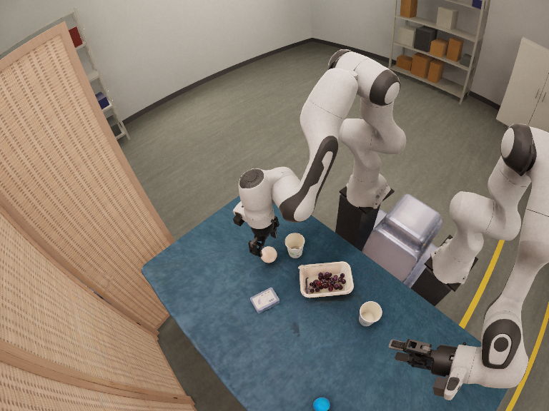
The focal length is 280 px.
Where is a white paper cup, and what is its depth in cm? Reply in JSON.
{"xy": [295, 239], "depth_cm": 106.4}
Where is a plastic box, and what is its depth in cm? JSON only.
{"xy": [263, 297], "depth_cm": 93.9}
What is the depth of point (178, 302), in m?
0.979
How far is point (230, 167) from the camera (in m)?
2.594
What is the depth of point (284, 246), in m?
1.102
